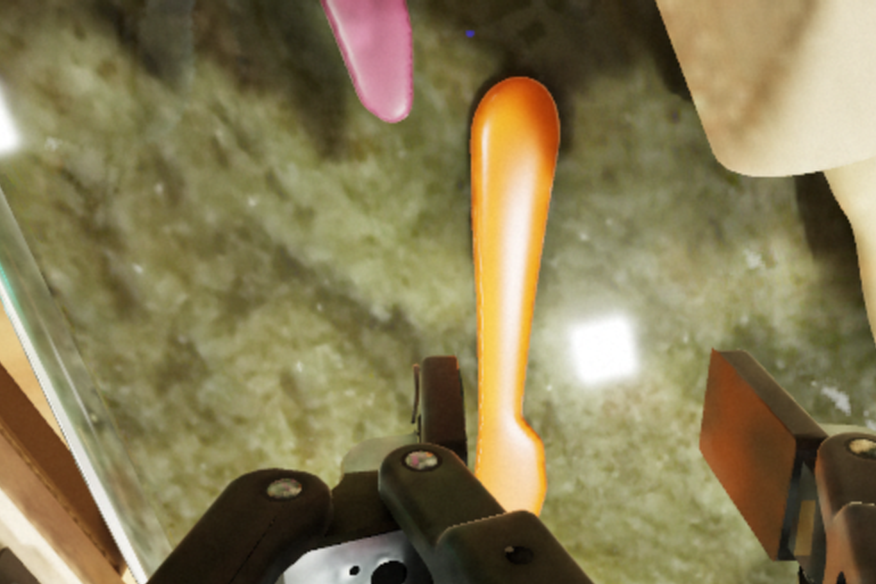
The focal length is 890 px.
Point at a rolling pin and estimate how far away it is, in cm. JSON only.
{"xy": [869, 104], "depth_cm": 16.7}
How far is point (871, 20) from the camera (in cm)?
16.0
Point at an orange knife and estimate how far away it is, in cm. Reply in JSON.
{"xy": [511, 145], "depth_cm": 22.1}
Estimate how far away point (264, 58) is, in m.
0.218
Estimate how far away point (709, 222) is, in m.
0.241
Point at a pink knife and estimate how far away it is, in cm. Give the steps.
Pixel: (359, 29)
Edges: (346, 66), (412, 40)
Span in the image = sqrt((412 - 346)^2 + (66 - 40)^2) = 71 px
Actual span ≈ 1.7 cm
Distance = focal length * actual span / span in the image = 890 * 1.7 / 71 = 21.3 cm
